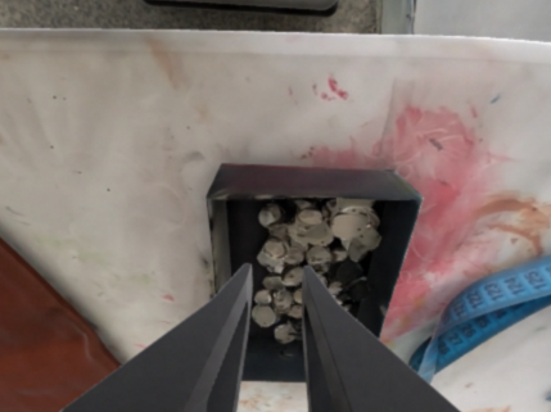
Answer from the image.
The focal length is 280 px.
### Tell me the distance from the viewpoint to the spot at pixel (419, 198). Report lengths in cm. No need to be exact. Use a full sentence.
The distance between the lens and the spot at pixel (419, 198) is 11 centimetres.

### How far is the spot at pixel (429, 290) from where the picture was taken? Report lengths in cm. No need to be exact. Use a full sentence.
The camera sees the spot at pixel (429, 290) at a depth of 17 centimetres.

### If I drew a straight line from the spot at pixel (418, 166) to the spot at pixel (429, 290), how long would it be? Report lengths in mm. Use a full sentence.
From the spot at pixel (418, 166) to the spot at pixel (429, 290) it is 83 millimetres.

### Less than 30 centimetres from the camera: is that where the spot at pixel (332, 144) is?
yes

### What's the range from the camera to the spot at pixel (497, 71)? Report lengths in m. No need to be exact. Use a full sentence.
Relative to the camera, the spot at pixel (497, 71) sits at a depth of 0.11 metres.

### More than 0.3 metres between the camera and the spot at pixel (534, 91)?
no

